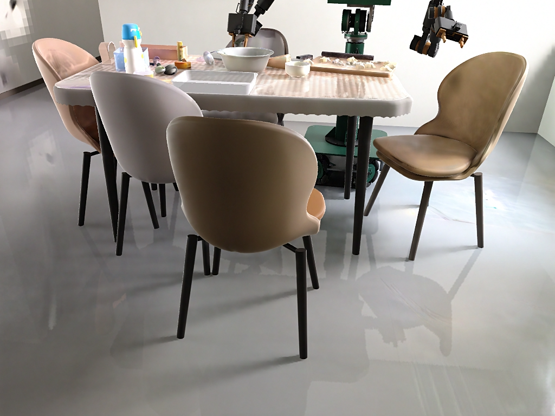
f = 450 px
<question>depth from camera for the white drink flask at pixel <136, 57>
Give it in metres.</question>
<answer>1.85</answer>
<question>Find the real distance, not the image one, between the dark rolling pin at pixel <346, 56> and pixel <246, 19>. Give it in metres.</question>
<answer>0.52</answer>
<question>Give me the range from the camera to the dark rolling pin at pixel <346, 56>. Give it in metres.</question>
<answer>2.23</answer>
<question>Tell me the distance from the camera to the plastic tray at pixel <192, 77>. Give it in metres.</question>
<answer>1.83</answer>
